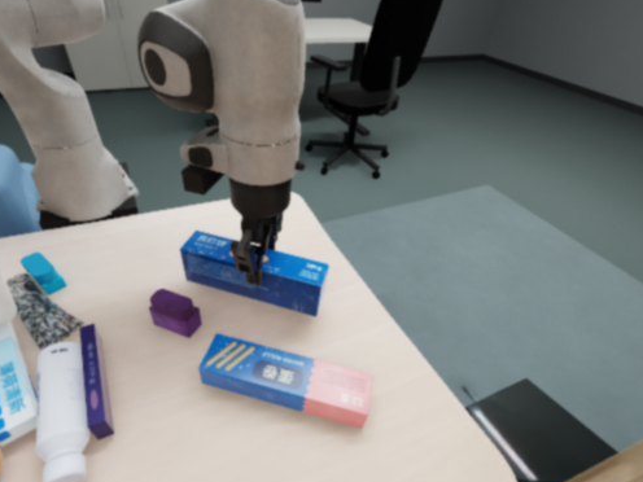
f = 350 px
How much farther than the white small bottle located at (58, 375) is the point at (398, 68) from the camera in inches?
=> 69 inches
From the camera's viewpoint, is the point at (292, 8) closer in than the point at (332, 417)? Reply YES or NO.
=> YES
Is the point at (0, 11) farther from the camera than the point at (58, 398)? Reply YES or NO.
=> YES
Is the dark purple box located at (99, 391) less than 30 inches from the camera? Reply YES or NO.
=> YES
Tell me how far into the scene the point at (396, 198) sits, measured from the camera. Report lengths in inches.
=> 93 inches
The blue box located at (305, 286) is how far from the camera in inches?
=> 19 inches
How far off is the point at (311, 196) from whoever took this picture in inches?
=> 90 inches
